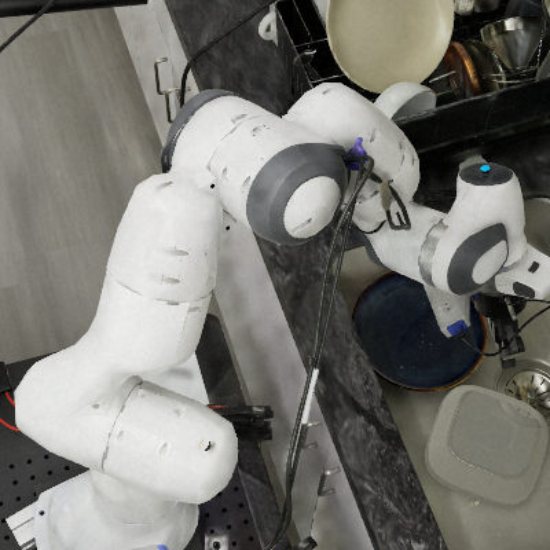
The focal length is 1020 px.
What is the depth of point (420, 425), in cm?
159.7
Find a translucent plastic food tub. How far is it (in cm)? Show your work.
Position in the image: (461, 453)
Edge pixels: (431, 427), (543, 464)
Size in the image = sqrt((543 - 431)^2 + (464 - 427)^2) = 118 px
Actual size ≈ 17.5 cm
Depth = focal length * actual size / size in the image = 1020 * 17.5 / 118 = 151.3 cm
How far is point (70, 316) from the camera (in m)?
2.461
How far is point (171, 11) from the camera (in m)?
1.819
